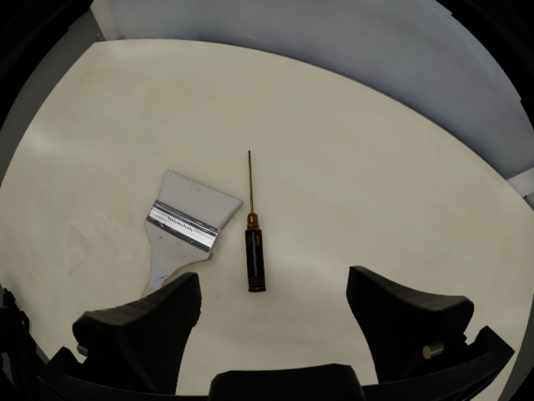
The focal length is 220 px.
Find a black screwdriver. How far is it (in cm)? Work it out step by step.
Pixel: (253, 228)
Edge pixels: (248, 166), (257, 292)
Size in the image = √((257 - 248)² + (292 - 166)²) = 126 px
Actual size ≈ 14.2 cm
Distance from the camera = focal length × actual size / size in the image = 220 × 14.2 / 126 = 24.8 cm
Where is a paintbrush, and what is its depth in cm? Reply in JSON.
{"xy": [180, 229], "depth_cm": 22.5}
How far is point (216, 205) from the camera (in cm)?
23.4
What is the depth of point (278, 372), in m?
0.023
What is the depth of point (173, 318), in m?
0.078
